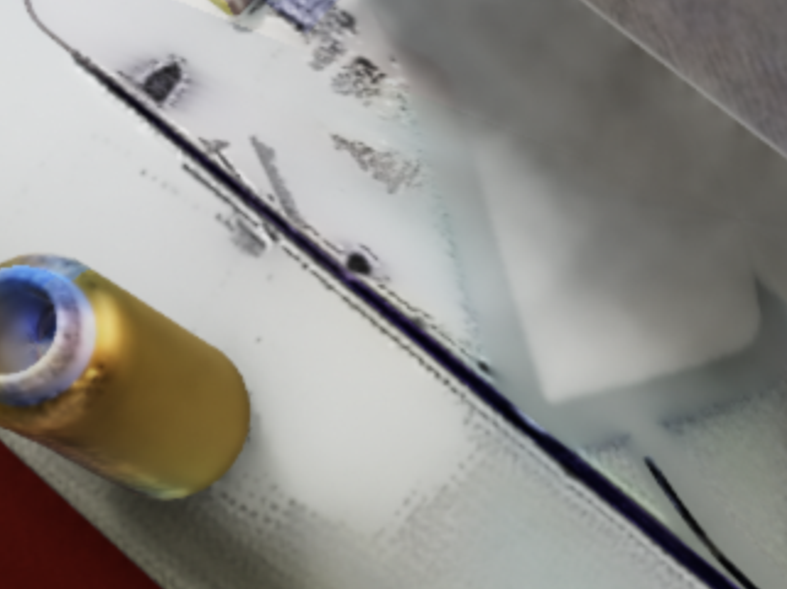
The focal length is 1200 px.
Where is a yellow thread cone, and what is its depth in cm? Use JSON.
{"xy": [33, 381], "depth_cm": 25.0}
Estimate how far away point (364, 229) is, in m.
0.365
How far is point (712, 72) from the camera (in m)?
0.209
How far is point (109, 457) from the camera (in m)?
0.293
